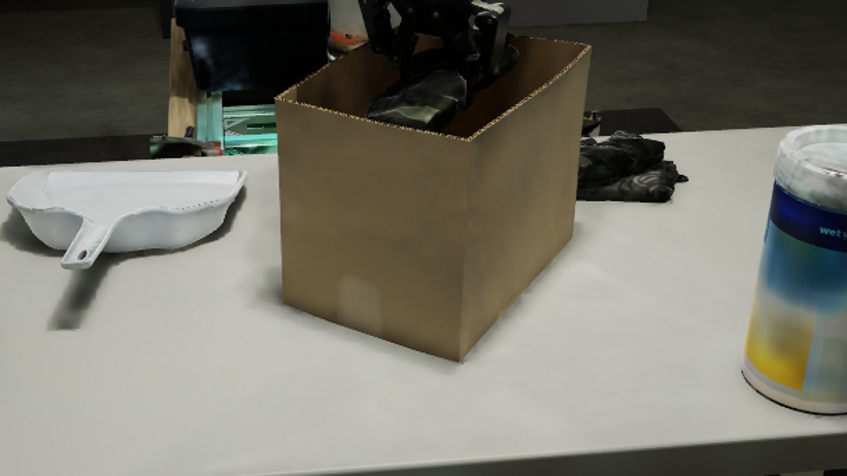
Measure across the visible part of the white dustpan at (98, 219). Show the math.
True span ≈ 20.5 cm
Edge pixels: (24, 219), (223, 219)
Span in pixels = 223 − 24 = 199 px
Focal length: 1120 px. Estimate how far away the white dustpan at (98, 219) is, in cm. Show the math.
Depth = focal length × true span ÷ span in pixels = 1120 × 20.5 ÷ 199 = 115.4 cm
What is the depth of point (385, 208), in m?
0.958
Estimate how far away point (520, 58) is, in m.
1.139
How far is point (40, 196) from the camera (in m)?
1.265
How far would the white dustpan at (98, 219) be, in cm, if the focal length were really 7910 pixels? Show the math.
Depth = focal length × true span ÷ span in pixels = 7910 × 20.5 ÷ 199 = 814.8 cm
